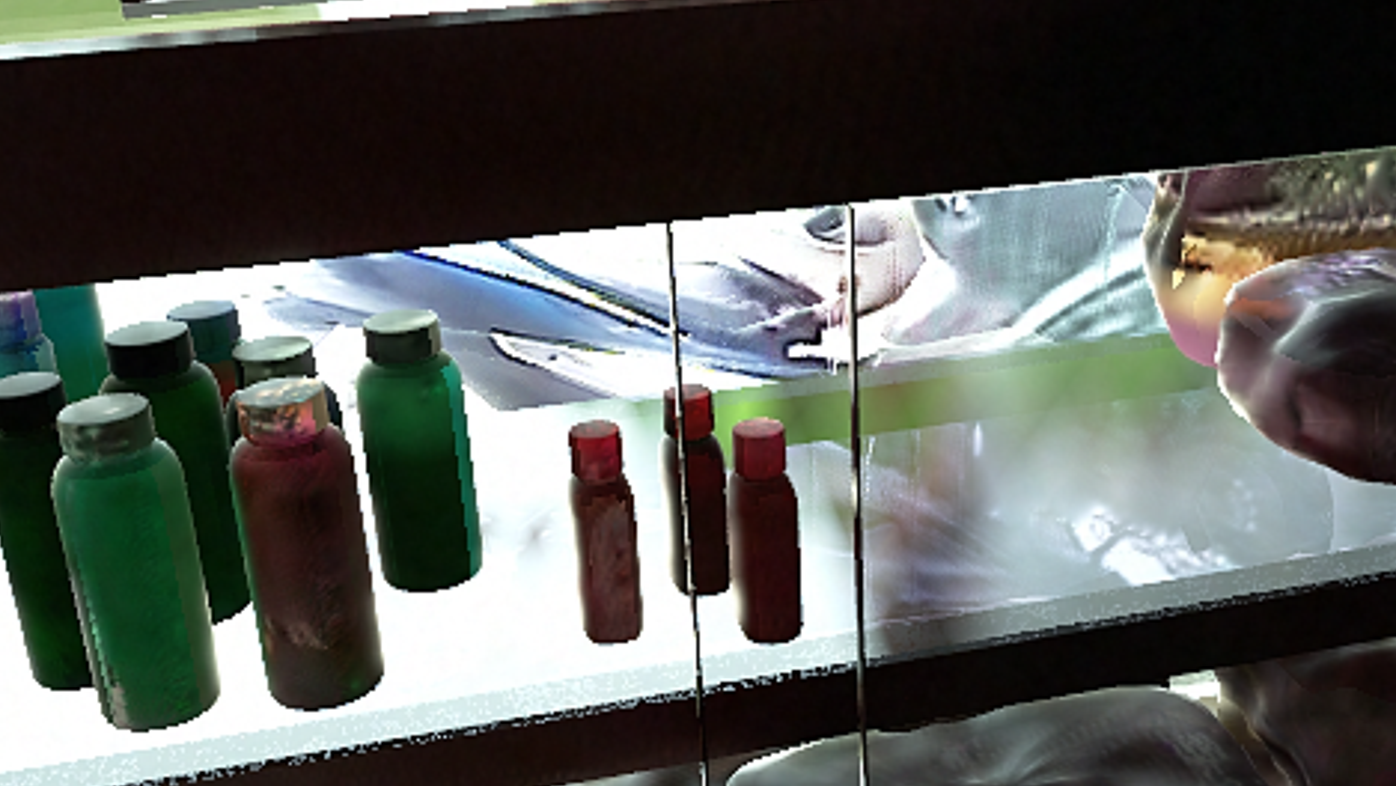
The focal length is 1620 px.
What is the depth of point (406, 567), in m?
0.586
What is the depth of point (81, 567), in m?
0.491
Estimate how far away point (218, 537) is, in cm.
56.7
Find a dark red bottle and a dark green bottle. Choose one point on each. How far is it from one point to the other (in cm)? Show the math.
Dark red bottle: at (596, 516), depth ≈ 53.2 cm
Dark green bottle: at (421, 433), depth ≈ 56.8 cm
Offset across the image ≈ 7.1 cm
Depth offset = 56.8 - 53.2 = 3.6 cm
Total distance = √(offset across the image² + depth offset²) = √(7.1² + 3.6²) = 8.0 cm
